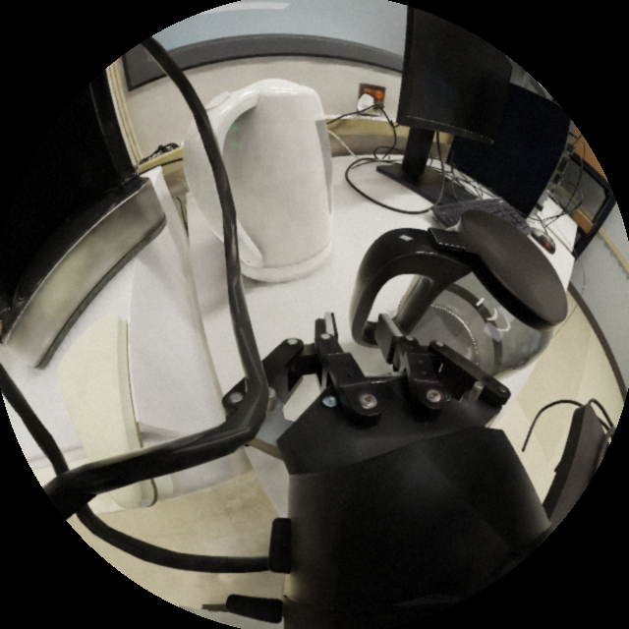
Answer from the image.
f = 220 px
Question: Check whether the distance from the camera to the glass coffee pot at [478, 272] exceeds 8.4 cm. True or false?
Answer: true

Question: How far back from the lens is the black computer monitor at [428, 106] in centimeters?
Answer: 24.1 cm

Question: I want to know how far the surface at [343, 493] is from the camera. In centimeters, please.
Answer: 3.4 cm

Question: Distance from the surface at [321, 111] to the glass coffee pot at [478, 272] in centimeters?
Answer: 20.9 cm

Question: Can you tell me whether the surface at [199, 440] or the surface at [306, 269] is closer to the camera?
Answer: the surface at [199, 440]

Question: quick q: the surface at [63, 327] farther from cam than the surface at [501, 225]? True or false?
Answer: false

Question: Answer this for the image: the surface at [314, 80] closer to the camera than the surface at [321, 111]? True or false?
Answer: false

